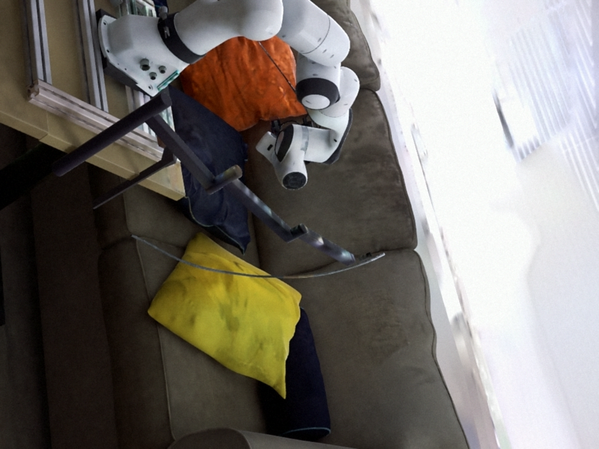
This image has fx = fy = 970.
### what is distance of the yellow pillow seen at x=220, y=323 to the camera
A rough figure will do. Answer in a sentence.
Measured from the camera, the yellow pillow seen at x=220, y=323 is 2.5 m away.

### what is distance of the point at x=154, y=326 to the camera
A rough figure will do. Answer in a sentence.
Measured from the camera, the point at x=154, y=326 is 2.4 m away.

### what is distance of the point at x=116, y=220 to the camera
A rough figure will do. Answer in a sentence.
Measured from the camera, the point at x=116, y=220 is 2.6 m away.

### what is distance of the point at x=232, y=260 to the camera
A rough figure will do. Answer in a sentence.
Measured from the camera, the point at x=232, y=260 is 2.7 m away.

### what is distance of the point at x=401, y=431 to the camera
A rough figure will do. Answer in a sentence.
Measured from the camera, the point at x=401, y=431 is 2.6 m away.

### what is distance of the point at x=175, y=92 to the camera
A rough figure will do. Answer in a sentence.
Measured from the camera, the point at x=175, y=92 is 2.8 m away.

